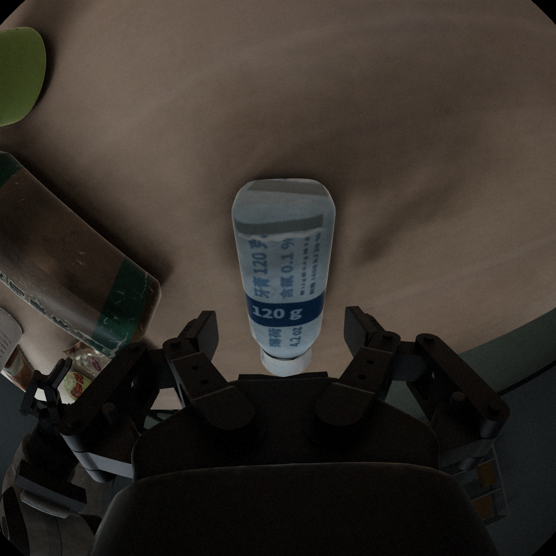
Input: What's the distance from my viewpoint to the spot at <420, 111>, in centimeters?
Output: 10.4 centimetres
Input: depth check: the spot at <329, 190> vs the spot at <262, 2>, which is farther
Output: the spot at <329, 190>
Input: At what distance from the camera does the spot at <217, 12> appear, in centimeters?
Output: 7.4 centimetres
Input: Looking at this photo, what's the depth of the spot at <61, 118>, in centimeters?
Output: 9.8 centimetres
